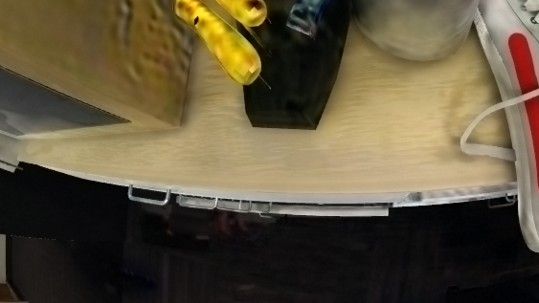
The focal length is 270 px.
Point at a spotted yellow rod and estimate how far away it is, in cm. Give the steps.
Pixel: (232, 41)
Endpoints: (212, 53), (237, 31)
Apparent size = sqrt((237 - 212)^2 + (53 - 31)^2) = 33 px
Actual size ≈ 1.4 cm
Distance from the camera = focal length * actual size / apparent size = 270 * 1.4 / 33 = 11.5 cm
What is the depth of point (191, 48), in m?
0.279
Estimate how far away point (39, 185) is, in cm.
101.0
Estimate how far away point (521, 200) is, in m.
0.097
